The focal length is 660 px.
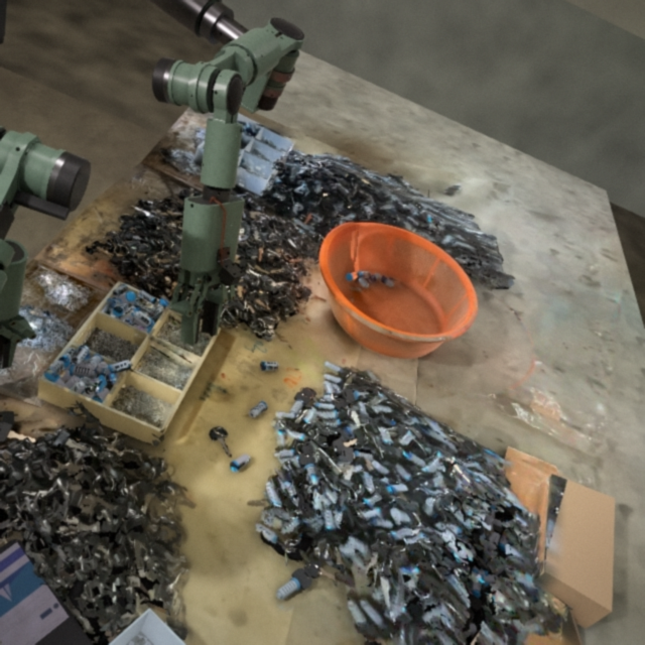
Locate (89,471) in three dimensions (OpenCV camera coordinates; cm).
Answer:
(-29.4, 18.7, 82.6)

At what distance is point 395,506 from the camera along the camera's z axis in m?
0.937

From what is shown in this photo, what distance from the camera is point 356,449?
3.382ft

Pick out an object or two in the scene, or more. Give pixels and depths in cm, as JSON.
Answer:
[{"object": "cream compartment tray", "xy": [113, 419], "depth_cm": 91.6}, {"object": "orange basket", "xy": [401, 321], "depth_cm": 135.2}]

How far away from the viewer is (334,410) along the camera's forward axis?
1.064 meters

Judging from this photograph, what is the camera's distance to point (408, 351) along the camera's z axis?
124.2 centimetres

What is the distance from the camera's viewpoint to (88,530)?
0.788 metres

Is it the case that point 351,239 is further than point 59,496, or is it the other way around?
point 351,239

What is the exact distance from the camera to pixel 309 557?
87.5 cm

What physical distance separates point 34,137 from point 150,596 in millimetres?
524

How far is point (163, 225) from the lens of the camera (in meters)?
1.245

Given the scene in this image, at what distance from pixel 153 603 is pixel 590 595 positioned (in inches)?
24.37

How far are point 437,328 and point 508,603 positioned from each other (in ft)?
1.956

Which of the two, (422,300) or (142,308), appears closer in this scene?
(142,308)

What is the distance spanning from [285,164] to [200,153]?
0.195m

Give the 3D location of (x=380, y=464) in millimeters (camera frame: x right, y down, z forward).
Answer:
(89, 217, 1006)

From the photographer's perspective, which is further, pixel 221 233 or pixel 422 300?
pixel 422 300

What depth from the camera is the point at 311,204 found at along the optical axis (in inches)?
57.77
